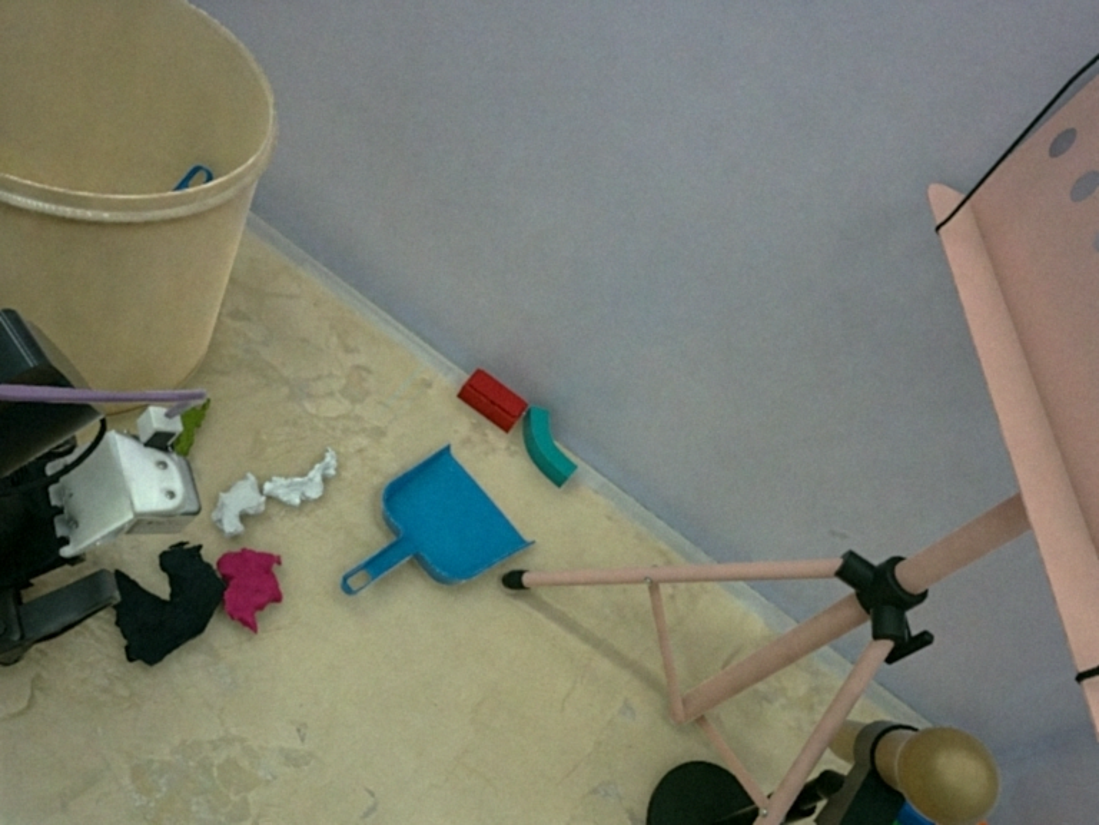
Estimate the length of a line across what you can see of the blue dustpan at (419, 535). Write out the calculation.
Physical size ≈ 10.0 cm
Edges: (386, 485), (451, 585)
Size in the image = √((451 - 386)² + (585 - 485)²) = 119 px
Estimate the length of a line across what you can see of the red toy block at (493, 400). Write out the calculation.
Physical size ≈ 6.2 cm
Edges: (466, 381), (518, 419)
Size in the image = √((518 - 466)² + (419 - 381)²) = 64 px
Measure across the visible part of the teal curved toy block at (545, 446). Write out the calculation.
Physical size ≈ 8.2 cm
Edges: (527, 411), (565, 483)
Size in the image = √((565 - 527)² + (483 - 411)²) = 81 px
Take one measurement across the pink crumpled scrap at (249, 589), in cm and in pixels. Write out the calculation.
Physical size ≈ 6.1 cm
Edges: (248, 548), (251, 629)
Size in the image = √((251 - 248)² + (629 - 548)²) = 81 px
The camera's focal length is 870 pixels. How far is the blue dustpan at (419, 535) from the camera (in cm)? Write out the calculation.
Distance from the camera = focal length × physical size / size in the image = 870 × 10.0 / 119 = 73.1 cm
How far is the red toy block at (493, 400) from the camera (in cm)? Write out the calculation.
Distance from the camera = focal length × physical size / size in the image = 870 × 6.2 / 64 = 84.3 cm
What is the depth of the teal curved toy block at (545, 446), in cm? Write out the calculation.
Distance from the camera = focal length × physical size / size in the image = 870 × 8.2 / 81 = 88.1 cm
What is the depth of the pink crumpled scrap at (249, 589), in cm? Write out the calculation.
Distance from the camera = focal length × physical size / size in the image = 870 × 6.1 / 81 = 65.5 cm
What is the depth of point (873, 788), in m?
0.529
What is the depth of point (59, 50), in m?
0.645
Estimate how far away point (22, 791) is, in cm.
52.8
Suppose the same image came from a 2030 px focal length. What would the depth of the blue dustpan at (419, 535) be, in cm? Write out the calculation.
Distance from the camera = focal length × physical size / size in the image = 2030 × 10.0 / 119 = 170.6 cm
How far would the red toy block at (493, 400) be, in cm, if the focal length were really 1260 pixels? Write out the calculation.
Distance from the camera = focal length × physical size / size in the image = 1260 × 6.2 / 64 = 122.1 cm
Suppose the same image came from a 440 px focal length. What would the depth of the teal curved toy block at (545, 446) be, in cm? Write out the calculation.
Distance from the camera = focal length × physical size / size in the image = 440 × 8.2 / 81 = 44.5 cm
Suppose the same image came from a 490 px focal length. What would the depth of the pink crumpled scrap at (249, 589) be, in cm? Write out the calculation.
Distance from the camera = focal length × physical size / size in the image = 490 × 6.1 / 81 = 36.9 cm
